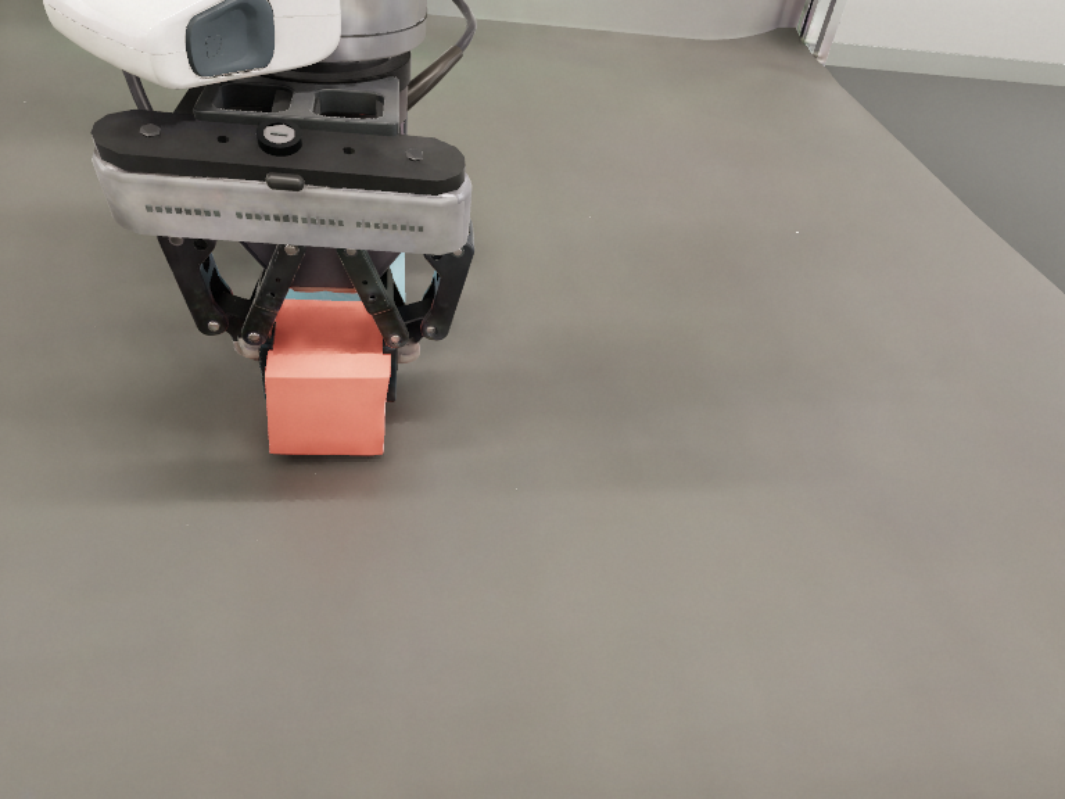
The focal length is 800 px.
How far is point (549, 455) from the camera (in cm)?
45.1
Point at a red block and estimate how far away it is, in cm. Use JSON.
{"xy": [309, 393], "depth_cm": 39.3}
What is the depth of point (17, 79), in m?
0.736
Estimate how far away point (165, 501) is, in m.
0.394
